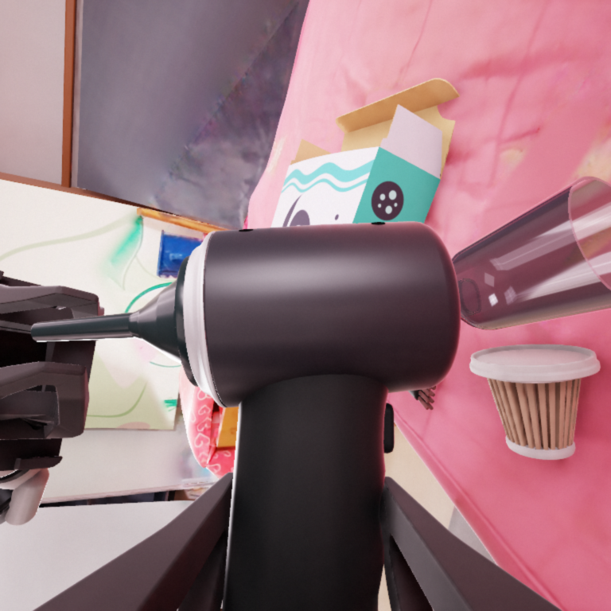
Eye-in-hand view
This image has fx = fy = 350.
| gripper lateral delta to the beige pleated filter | 10 cm right |
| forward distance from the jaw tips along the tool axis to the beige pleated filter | 5 cm |
